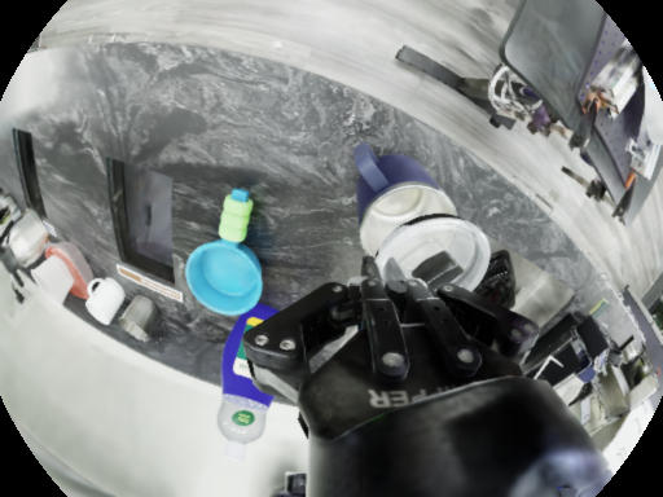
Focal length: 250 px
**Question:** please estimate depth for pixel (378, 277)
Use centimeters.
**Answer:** Approximately 13.7 cm.

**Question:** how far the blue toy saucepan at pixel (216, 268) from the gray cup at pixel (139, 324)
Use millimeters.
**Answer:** 272 mm or so.

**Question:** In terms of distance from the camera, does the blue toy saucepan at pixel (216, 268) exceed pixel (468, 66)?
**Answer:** No.

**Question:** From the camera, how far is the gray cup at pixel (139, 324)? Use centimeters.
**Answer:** That's 40.8 cm.

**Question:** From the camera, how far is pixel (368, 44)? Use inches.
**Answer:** About 31.2 in.

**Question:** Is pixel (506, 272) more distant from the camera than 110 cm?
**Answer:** No.

